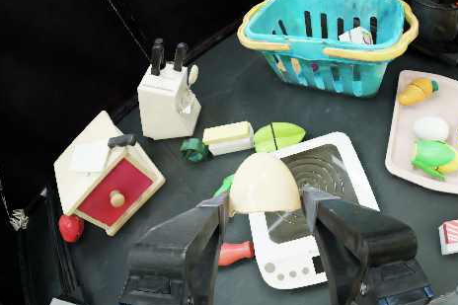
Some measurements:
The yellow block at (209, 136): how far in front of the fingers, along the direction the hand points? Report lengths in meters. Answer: 0.248 meters
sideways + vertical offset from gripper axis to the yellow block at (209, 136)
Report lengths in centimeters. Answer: 7.4 centimeters left; 7.9 centimeters down
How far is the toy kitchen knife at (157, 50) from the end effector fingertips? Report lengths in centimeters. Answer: 30.5 centimeters
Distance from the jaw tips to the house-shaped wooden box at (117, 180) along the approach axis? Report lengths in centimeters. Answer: 17.8 centimeters
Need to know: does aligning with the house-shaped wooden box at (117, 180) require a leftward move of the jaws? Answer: yes
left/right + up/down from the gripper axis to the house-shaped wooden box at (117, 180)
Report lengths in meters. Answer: 0.217 meters left; 0.119 meters down
